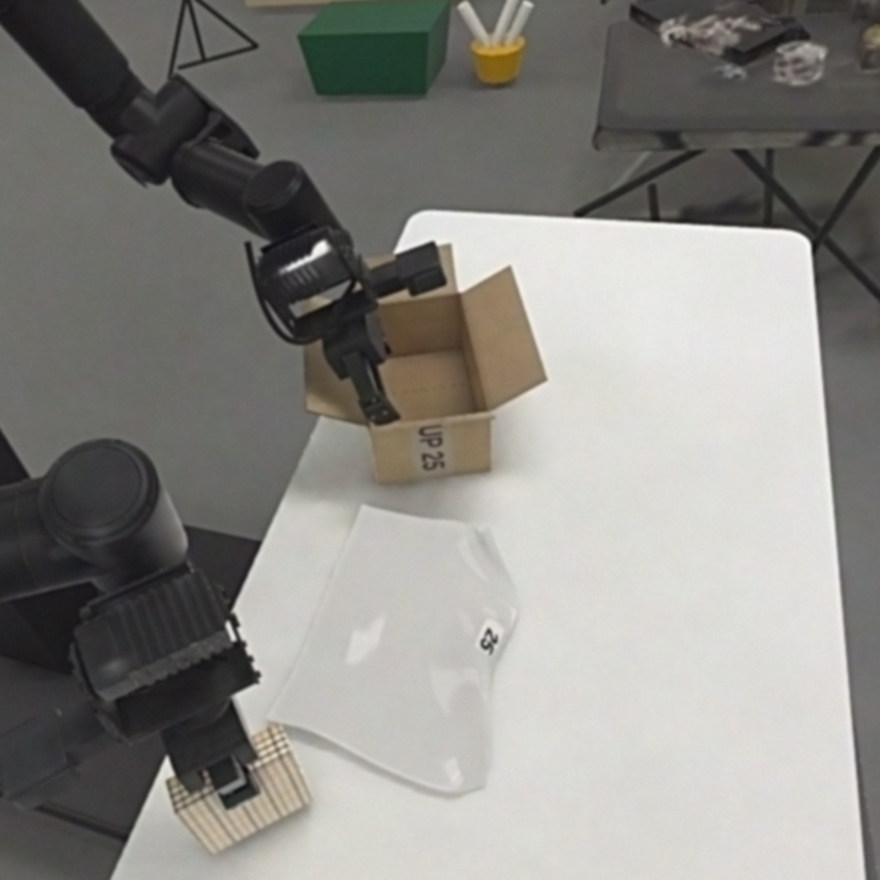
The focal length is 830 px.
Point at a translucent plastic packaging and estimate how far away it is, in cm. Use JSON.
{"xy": [372, 640], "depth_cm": 84.5}
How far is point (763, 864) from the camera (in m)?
0.67
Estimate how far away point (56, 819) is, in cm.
133.5
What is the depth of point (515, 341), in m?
0.94
